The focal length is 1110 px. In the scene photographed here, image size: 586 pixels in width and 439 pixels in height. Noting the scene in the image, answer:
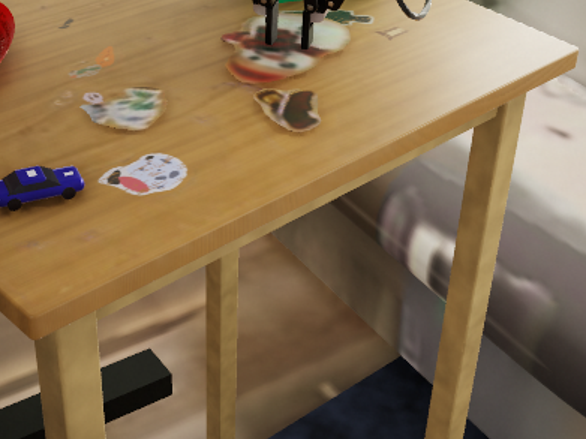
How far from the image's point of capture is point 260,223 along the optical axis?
0.818 meters

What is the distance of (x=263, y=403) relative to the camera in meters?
1.978

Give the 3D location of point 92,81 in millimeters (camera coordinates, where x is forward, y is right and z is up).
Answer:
(949, -171, 117)

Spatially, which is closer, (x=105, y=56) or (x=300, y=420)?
(x=105, y=56)

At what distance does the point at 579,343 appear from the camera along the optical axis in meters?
1.557

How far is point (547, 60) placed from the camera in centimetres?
102.0

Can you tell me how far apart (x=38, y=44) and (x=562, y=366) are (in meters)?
0.909

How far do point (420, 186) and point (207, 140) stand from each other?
3.241ft

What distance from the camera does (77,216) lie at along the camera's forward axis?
788 millimetres

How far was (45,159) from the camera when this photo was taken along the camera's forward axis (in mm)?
847

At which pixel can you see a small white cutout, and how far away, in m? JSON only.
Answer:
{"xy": [141, 107], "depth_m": 0.912}

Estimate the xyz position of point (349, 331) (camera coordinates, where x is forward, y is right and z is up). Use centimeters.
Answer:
(214.6, 11.0, -21.6)

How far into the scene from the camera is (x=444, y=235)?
5.747 feet

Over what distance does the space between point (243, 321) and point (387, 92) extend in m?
1.251

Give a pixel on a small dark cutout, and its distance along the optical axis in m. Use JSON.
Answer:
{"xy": [275, 104], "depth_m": 0.926}

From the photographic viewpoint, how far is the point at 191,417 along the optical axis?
6.376 ft

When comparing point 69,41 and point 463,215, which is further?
point 463,215

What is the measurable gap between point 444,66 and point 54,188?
15.21 inches

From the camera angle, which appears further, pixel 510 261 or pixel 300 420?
pixel 300 420
